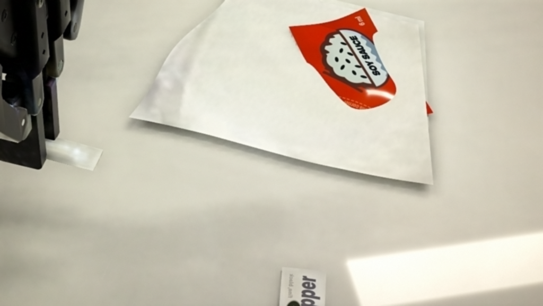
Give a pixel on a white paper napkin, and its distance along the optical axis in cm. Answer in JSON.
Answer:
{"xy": [203, 80], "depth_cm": 64.6}

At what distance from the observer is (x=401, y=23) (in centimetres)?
68.7

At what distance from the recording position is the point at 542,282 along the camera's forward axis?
1.897 ft

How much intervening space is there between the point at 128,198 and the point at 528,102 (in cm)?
22.2

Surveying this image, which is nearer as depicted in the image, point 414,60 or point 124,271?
point 124,271

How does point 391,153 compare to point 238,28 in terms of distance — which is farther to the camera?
point 238,28

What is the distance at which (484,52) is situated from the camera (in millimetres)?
681

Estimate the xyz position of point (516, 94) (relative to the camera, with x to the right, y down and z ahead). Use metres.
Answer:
(0.132, -0.031, 0.661)

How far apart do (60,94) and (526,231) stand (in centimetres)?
24.8

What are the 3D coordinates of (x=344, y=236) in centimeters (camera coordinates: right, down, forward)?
(3.5, 4.0, 58.9)

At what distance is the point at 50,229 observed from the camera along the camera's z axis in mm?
580

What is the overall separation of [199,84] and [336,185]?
9.4 centimetres

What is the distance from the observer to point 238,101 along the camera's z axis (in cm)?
63.8

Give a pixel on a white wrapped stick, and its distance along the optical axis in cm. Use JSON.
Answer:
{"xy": [91, 159], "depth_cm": 55.3}

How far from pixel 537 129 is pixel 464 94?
0.141ft

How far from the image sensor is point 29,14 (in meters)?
0.47

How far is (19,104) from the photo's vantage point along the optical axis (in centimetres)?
50.8

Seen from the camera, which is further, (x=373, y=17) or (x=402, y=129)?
(x=373, y=17)

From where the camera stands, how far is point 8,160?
0.55m
